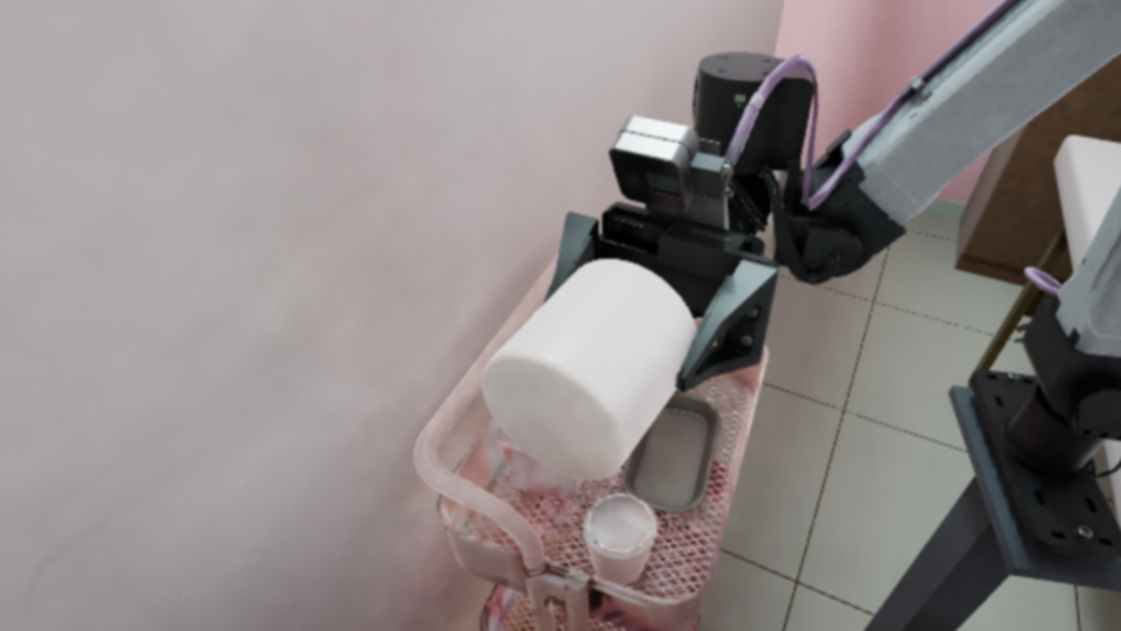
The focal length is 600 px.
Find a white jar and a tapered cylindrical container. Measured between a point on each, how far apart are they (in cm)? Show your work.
White jar: pixel (629, 319), depth ≈ 28.0 cm
Tapered cylindrical container: pixel (626, 546), depth ≈ 60.4 cm
Difference in the image plane ≈ 20.9 cm
Depth difference = 60.4 - 28.0 = 32.4 cm
Distance = √(difference in the image plane² + depth difference²) = √(20.9² + 32.4²) = 38.6 cm
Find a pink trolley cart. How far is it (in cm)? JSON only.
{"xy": [679, 613], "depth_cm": 58.1}
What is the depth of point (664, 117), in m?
1.080
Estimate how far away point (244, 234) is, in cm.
40.4
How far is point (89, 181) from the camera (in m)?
0.315
